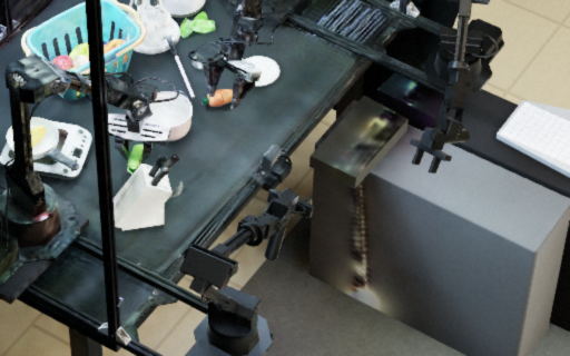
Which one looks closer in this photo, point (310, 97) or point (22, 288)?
point (22, 288)

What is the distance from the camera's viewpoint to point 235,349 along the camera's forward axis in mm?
3965

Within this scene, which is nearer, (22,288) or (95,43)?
(95,43)

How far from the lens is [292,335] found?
16.444 ft

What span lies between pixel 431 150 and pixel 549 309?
0.90m

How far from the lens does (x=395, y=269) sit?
4.92 metres

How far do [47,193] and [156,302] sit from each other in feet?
1.10

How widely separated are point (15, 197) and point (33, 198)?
3.76 inches

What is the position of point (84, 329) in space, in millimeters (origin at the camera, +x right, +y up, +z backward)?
(-420, -317, -4062)

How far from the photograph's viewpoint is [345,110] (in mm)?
4864

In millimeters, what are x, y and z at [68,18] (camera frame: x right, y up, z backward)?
(-504, 372, -4528)

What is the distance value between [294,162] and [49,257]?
1.41 m

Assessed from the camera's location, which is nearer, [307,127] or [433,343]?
[307,127]

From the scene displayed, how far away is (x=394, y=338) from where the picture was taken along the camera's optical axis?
5012mm

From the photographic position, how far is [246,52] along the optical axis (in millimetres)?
4629

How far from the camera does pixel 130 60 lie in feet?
15.10

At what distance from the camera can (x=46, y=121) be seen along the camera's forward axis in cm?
437.7

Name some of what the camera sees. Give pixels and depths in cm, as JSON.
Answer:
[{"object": "green toy vegetable", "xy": [200, 27], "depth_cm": 465.9}, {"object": "white pan", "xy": [50, 144], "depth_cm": 436.2}, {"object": "toy knife block", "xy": [131, 205], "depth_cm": 418.5}]
